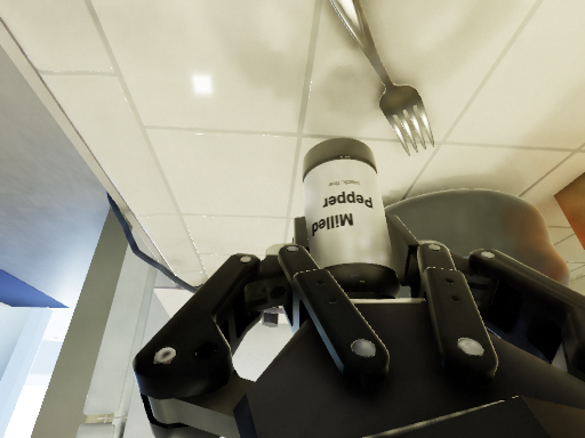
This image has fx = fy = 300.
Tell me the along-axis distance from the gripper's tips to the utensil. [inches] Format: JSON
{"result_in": 0.5}

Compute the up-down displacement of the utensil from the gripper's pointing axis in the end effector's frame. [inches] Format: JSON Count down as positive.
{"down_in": -4.2}

